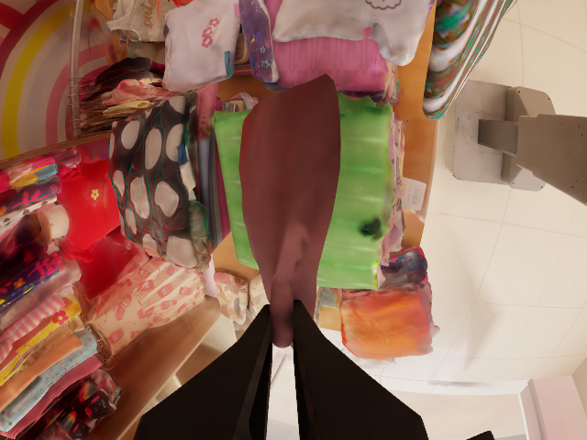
Guess how far the clothes rail at (x=76, y=35) is from the lens.
Answer: Its depth is about 421 mm.
Quick one: depth of the spot at pixel (x=119, y=131)?
Answer: The camera is 328 mm from the spot at pixel (x=119, y=131).
What distance is the black polka dot shirt at (x=169, y=182) from the camera at?
Answer: It's 266 mm away.
How far is the spot at pixel (x=415, y=329) from where the picture was taken?
Answer: That's 433 mm.
Which is the far one, the spot at pixel (x=117, y=341) or the orange shirt at (x=393, y=317)?
Answer: The spot at pixel (x=117, y=341) is farther.
